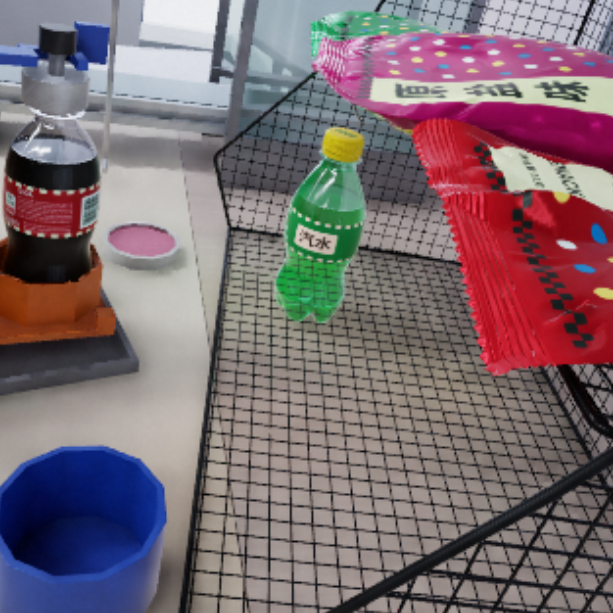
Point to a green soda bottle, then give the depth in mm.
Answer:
(328,243), 524 mm

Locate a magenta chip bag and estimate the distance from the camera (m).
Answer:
[566,116], 0.304 m

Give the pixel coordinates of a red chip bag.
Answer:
(539, 216)

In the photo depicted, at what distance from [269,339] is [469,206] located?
32.7 centimetres

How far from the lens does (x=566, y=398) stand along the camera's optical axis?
548 mm

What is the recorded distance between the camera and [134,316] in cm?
54.2

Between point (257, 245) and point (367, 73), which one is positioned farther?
point (257, 245)

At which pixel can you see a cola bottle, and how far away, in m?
[47, 200], 0.425 m

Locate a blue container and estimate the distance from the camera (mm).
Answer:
(83,592), 301 mm

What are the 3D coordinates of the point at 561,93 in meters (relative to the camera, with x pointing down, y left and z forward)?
(-0.096, -0.114, 0.313)

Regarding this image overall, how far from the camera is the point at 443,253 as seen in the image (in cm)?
74.1

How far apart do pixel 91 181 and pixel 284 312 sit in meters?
0.21

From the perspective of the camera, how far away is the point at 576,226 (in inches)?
9.45

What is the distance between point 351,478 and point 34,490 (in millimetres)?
187

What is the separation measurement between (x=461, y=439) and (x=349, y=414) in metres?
0.08

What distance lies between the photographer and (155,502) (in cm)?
34.6

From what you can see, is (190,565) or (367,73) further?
(190,565)

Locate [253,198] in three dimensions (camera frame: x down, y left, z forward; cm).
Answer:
(-11.9, 5.8, 76.2)

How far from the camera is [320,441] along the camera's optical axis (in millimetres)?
470

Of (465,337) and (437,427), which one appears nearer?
(437,427)

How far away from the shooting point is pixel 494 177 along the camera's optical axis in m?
0.27

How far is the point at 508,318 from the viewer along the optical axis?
0.20 meters
